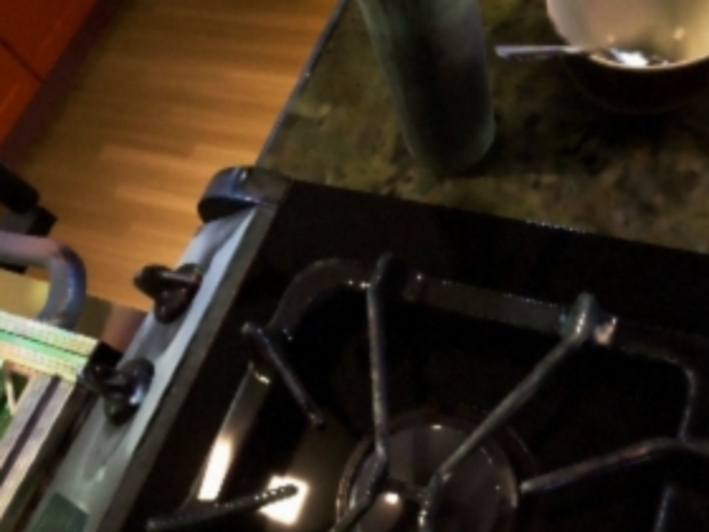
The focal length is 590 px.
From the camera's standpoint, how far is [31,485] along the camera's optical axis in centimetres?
45.7

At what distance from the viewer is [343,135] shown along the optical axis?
1.432 feet

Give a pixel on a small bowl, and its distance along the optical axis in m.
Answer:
[700,21], 0.363 m

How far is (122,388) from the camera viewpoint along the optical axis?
15.01 inches

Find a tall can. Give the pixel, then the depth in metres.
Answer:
[426,51], 0.315 metres

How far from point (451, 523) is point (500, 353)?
101 mm

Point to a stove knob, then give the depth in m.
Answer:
[120, 388], 0.381 m

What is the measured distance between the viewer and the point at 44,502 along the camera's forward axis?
0.419 m

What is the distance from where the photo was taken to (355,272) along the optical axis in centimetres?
33.6

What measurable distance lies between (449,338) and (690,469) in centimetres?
14.6

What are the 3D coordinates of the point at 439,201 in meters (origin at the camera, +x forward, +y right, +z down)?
(0.383, 0.057, -0.036)

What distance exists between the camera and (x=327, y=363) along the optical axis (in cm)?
34.5

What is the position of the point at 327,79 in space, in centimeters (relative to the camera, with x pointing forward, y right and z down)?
(46.9, -1.2, -12.5)

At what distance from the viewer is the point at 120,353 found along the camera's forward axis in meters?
0.510

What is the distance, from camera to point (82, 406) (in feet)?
1.640

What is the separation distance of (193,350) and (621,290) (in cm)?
25.3

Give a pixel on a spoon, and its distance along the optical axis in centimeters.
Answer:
(520, 49), 28.6 centimeters
